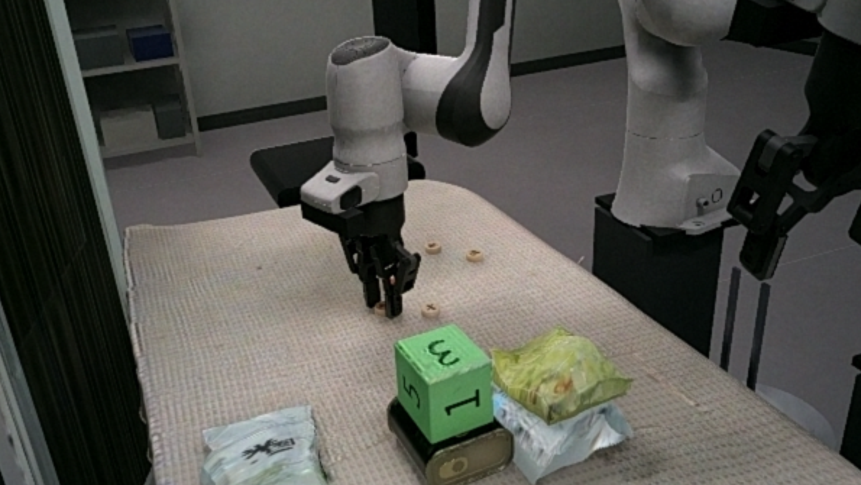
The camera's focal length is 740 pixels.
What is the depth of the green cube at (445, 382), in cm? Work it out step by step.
Physical span ≈ 9.7 cm
Endpoints: (428, 331), (462, 432)
Span in pixels = sqrt((462 - 428)^2 + (432 - 331)^2) = 107 px
Distance = focal length * physical span / span in pixels = 740 * 9.7 / 107 = 67.1 cm
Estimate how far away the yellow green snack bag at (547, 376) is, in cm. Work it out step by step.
Physical span ≈ 10.4 cm
Endpoints: (505, 392), (605, 356)
Span in pixels = sqrt((605 - 505)^2 + (392 - 356)^2) = 106 px
Distance = focal length * physical span / span in pixels = 740 * 10.4 / 106 = 72.6 cm
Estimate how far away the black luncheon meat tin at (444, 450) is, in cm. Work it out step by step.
Physical span ≈ 10.5 cm
Endpoints: (399, 441), (509, 463)
Span in pixels = sqrt((509 - 399)^2 + (463 - 441)^2) = 112 px
Distance = focal length * physical span / span in pixels = 740 * 10.5 / 112 = 69.4 cm
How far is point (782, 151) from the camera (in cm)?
41.9
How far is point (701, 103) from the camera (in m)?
1.069
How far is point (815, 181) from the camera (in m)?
0.450
